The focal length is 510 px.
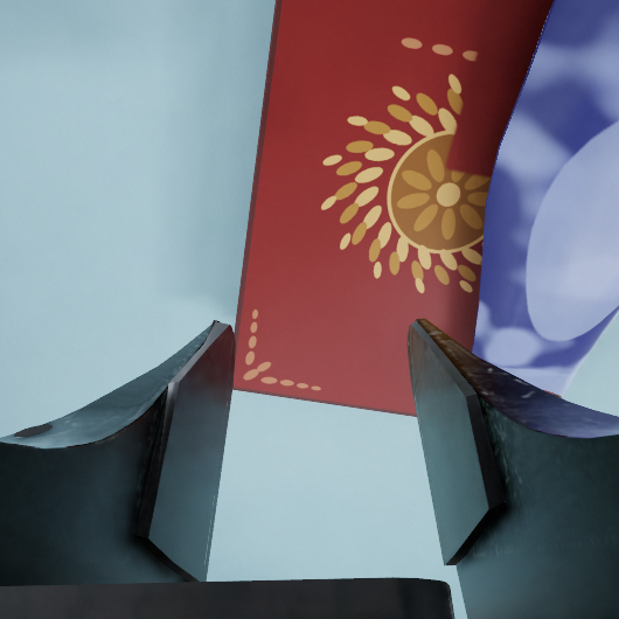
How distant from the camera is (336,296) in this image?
0.232 m

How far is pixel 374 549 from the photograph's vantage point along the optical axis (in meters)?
0.380

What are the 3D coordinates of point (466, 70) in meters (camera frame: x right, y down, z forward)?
(0.059, -0.090, 0.190)

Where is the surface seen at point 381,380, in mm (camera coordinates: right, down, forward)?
(36, 35, 252)

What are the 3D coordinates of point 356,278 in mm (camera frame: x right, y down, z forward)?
(21, -14, 228)

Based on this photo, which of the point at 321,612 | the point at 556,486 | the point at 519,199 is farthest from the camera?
the point at 519,199

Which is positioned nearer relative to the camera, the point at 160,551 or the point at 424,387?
the point at 160,551

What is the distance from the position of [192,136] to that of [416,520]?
0.296m

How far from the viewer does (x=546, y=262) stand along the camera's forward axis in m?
0.185

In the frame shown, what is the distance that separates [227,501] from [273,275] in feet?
0.672

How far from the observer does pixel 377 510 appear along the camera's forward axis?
36.3cm

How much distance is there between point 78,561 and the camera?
2.59 inches

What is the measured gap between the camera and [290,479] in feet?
1.151

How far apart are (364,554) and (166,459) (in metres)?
0.337

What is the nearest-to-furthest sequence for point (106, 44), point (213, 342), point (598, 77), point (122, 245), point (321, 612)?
1. point (321, 612)
2. point (213, 342)
3. point (598, 77)
4. point (106, 44)
5. point (122, 245)

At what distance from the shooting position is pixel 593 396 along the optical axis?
12.45 inches

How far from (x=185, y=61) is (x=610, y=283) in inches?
8.12

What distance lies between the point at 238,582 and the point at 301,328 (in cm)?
20.8

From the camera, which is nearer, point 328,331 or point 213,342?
point 213,342

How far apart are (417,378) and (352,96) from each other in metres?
0.116

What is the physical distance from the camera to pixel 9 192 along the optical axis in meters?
0.266

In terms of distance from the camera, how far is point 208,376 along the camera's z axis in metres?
0.122

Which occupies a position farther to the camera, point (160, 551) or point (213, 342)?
point (213, 342)
